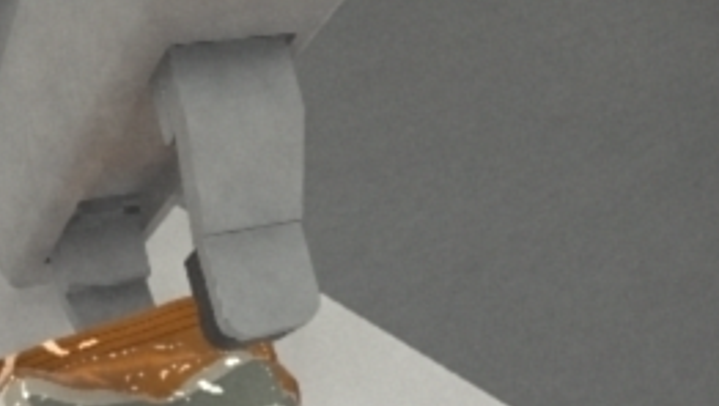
Are the camera and the point at <157, 336> separated by more than 0.1 meters? Return a boolean.
true
What's the distance from my viewpoint to the point at <481, 174> (m)?
2.006 meters
distance the point at <267, 240> and the point at <481, 174>
(in m)
1.806 meters
In this picture, how far from the camera is the point at <248, 267> (m)?
0.210 meters
Let me check the distance from the point at <166, 91> to the point at <264, 160>. (in m)
0.020 meters
Depth reading at the point at <166, 91> (m)?
0.210 meters
